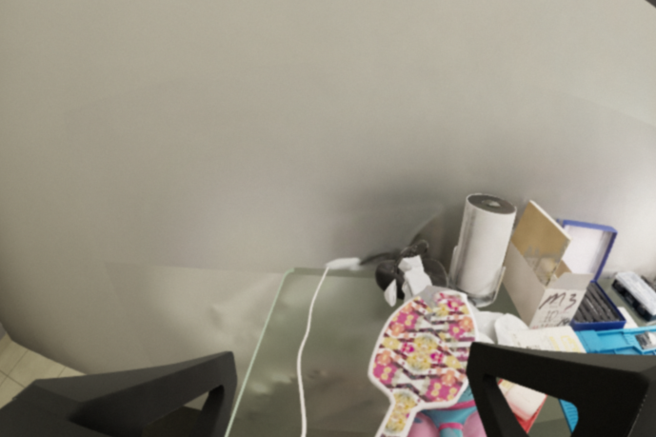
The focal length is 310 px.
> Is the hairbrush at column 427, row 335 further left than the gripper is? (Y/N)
N.
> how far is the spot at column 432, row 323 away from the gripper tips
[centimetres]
20 centimetres.
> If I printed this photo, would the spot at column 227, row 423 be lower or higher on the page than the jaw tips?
Lower.
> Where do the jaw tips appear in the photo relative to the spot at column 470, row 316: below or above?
Below.
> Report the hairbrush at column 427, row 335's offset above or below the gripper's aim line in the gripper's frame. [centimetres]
Down by 7 centimetres.
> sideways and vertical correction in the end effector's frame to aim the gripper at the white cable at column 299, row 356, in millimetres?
Left by 63 millimetres, then down by 187 millimetres.
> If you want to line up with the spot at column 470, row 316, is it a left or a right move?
Right.
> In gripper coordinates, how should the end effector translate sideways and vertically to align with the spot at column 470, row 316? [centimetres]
Right by 13 centimetres, then down by 6 centimetres.
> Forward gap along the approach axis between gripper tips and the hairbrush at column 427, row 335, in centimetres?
16 centimetres.
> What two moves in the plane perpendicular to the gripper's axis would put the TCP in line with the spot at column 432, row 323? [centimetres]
Right by 9 centimetres, then down by 6 centimetres.
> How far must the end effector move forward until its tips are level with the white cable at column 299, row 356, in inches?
13 inches.
